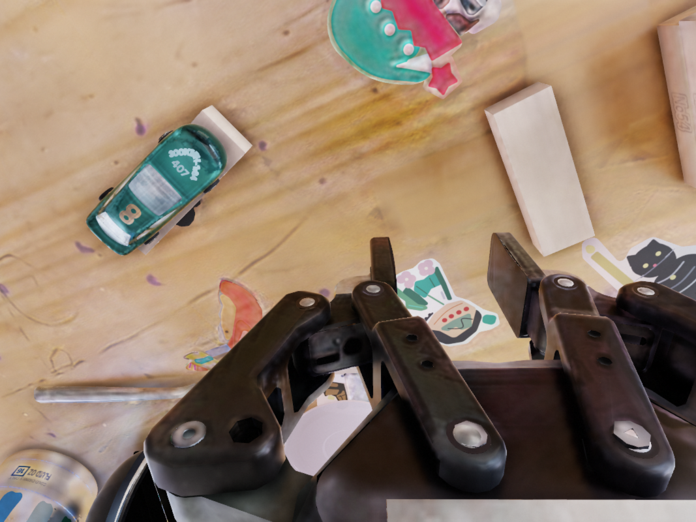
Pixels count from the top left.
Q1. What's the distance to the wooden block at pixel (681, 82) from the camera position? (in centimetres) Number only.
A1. 18.1

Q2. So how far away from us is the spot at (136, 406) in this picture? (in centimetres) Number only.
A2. 28.4

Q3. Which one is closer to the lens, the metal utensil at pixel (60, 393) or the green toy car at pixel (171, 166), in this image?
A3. green toy car

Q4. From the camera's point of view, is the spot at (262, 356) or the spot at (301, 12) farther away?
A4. spot at (301, 12)

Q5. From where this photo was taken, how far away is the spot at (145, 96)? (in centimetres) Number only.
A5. 19.6

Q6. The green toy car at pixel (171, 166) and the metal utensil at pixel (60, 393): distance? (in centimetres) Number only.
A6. 18.6

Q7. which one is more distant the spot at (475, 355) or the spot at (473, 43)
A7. spot at (475, 355)

